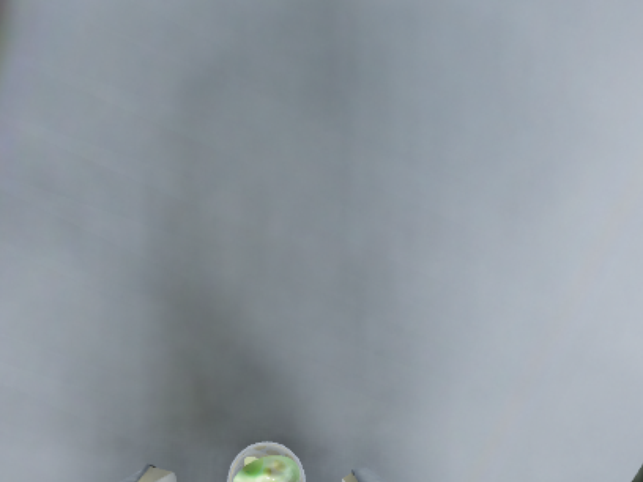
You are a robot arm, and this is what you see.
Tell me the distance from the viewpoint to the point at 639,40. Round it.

About 0.12 m

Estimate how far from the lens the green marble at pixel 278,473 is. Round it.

About 0.12 m

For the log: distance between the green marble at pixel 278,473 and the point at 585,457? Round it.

About 0.06 m

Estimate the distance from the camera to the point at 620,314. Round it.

About 0.13 m

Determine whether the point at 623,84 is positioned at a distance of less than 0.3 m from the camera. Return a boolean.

True

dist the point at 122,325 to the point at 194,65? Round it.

About 0.05 m

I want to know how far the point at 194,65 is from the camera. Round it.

About 0.12 m

